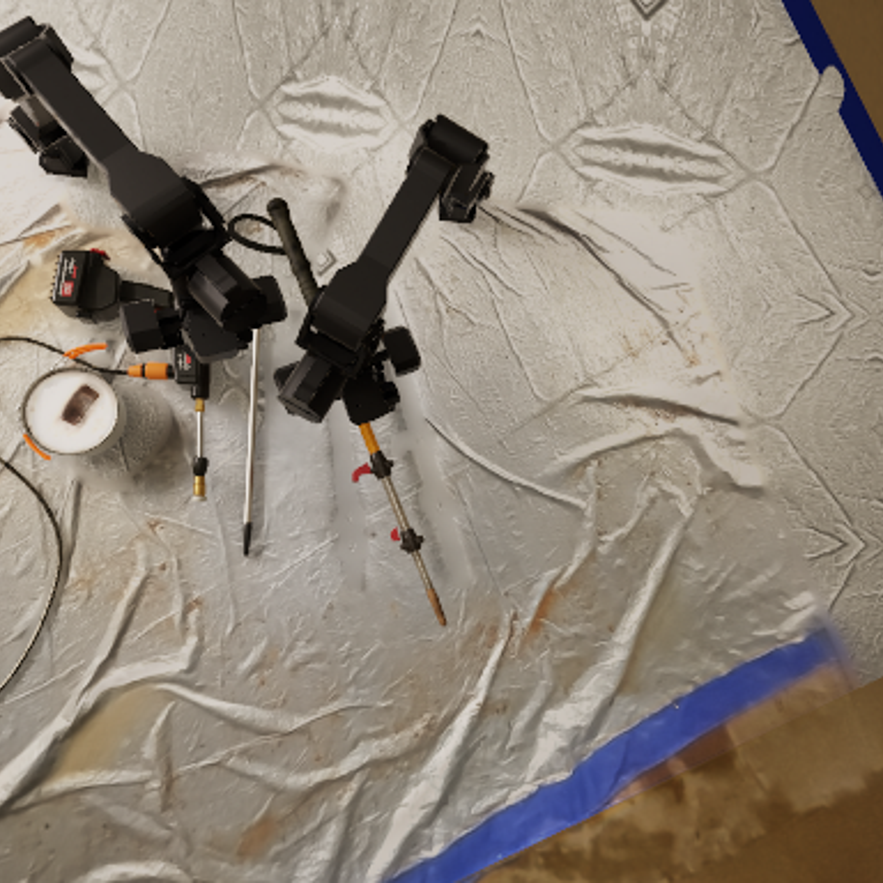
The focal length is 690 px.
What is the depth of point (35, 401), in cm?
97.6
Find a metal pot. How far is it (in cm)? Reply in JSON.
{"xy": [51, 398], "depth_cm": 98.1}
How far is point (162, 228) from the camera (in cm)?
67.2
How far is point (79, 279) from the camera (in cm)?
100.0
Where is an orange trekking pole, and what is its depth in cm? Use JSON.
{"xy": [375, 461], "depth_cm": 96.4}
